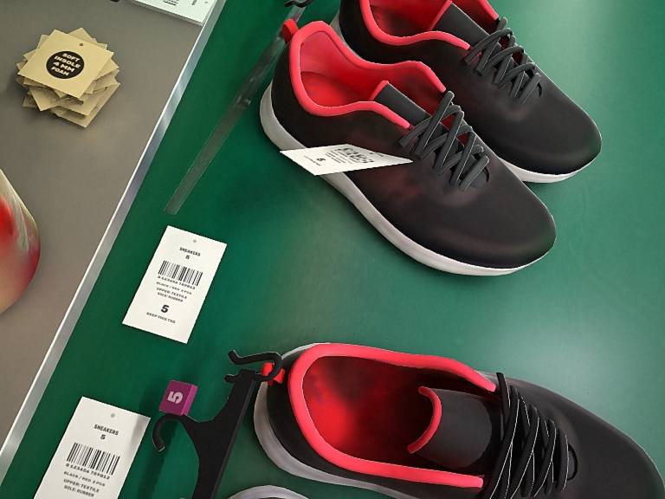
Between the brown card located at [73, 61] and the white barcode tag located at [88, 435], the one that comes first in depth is the white barcode tag.
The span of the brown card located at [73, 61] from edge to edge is 2 in.
